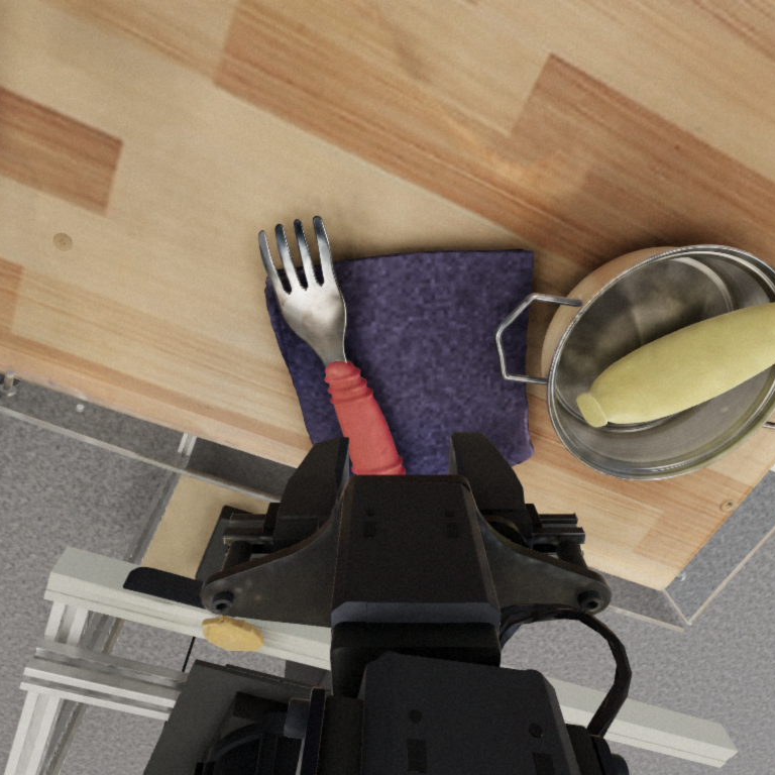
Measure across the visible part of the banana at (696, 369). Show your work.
True span ~ 3.0 cm
Edges: (680, 329), (709, 398)
Span in the image = sqrt((709 - 680)**2 + (398 - 329)**2) = 75 px
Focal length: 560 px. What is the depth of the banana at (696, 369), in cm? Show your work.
Distance from the camera = focal length * true span / span in the image = 560 * 3.0 / 75 = 22.4 cm
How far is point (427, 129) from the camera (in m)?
0.207
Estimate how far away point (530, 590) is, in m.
0.140
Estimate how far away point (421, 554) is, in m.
0.104
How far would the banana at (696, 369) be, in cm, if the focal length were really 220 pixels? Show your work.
Distance from the camera = focal length * true span / span in the image = 220 * 3.0 / 75 = 8.8 cm
